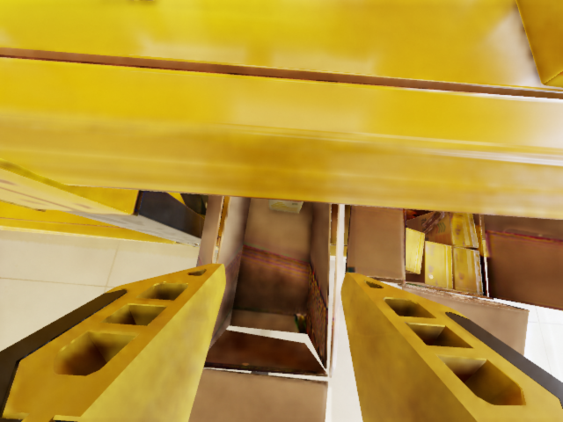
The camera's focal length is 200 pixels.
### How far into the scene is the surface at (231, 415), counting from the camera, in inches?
8 in

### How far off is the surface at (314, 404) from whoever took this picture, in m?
0.21 m

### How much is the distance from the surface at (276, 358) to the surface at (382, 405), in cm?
24 cm

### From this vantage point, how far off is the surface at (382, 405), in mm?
57 mm

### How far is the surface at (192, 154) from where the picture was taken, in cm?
7 cm

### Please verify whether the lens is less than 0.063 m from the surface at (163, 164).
No

